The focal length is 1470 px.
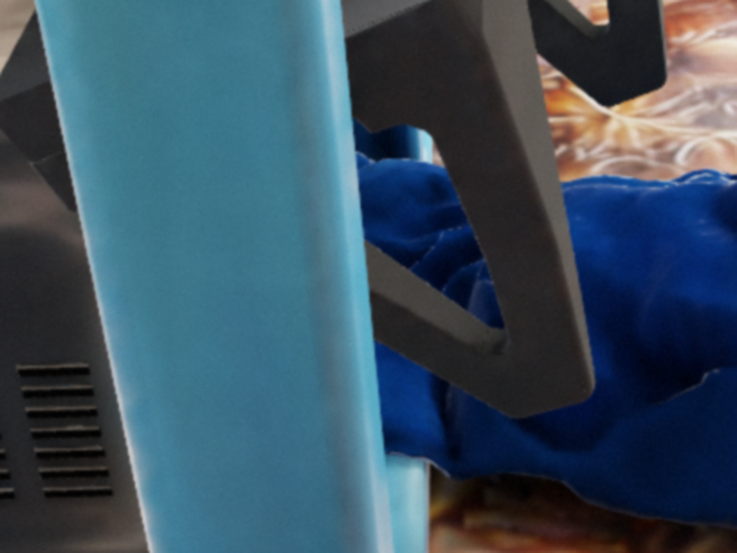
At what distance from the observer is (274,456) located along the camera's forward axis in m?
0.135

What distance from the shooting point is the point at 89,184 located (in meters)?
0.122

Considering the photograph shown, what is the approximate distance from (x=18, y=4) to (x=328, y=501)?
0.552 meters

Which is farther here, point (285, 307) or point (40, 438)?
point (40, 438)

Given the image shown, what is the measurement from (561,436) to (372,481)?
107 millimetres

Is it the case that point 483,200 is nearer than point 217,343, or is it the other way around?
point 217,343

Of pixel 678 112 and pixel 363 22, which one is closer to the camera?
pixel 363 22

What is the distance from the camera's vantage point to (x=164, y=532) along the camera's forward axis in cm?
14.1

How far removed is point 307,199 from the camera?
122mm

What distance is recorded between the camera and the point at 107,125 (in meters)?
0.119

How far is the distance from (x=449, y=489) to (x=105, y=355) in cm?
38.2

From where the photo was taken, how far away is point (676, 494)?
23.2 centimetres

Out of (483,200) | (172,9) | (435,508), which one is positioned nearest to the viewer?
(172,9)

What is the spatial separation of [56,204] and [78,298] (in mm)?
43

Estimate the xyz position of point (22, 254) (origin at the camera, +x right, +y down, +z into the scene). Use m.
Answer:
(-0.137, -0.009, 0.595)

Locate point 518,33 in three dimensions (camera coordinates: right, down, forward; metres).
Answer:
(0.018, -0.029, 0.173)

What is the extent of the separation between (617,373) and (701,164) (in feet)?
0.426

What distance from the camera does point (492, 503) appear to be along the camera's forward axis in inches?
9.91

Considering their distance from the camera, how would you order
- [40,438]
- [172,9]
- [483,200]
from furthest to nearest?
[40,438], [483,200], [172,9]

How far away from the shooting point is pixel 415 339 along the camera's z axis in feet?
0.693

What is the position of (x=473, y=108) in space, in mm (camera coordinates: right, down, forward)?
(12, -19, 169)

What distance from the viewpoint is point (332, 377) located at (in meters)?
0.131

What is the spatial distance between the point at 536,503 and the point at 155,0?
157 mm
